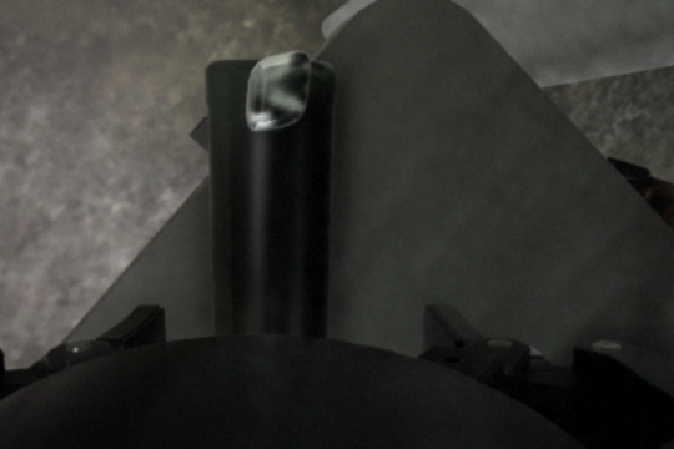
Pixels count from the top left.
To center the spot at pixel (232, 262) on the tool axis, the gripper moves 20 millimeters left and 18 millimeters up.
The left/right displacement of the spot at pixel (647, 245) relative to the tool tip is 138 millimeters right.
The approach depth from the fingertips to the spot at pixel (385, 223) is about 57 millimeters.
Taken left-right from the claw, the spot at pixel (385, 223) is located 31 millimeters right.
The end-effector-frame vertical offset from the gripper line to the spot at pixel (647, 245) comes out to 15 millimeters up.
Looking through the camera, the spot at pixel (232, 262) is about 191 millimeters away.
